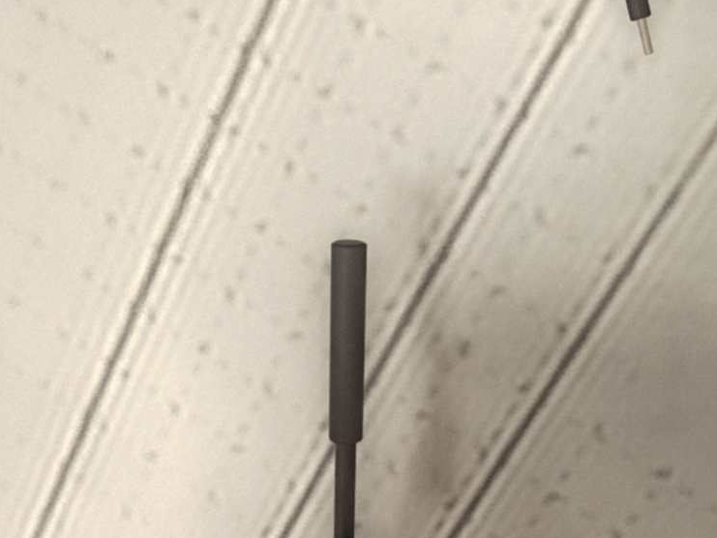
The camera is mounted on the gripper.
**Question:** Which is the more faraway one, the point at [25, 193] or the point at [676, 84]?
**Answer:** the point at [25, 193]

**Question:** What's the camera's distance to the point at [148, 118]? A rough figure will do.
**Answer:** approximately 0.13 m

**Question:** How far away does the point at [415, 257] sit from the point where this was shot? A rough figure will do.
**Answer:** approximately 0.12 m

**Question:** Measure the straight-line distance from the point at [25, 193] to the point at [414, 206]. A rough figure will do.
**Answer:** approximately 0.06 m

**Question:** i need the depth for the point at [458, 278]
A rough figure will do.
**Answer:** approximately 0.12 m

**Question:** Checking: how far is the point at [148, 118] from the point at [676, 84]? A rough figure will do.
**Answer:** approximately 0.07 m

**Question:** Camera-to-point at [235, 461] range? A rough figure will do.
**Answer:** approximately 0.14 m

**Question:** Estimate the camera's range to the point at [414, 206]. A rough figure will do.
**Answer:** approximately 0.12 m

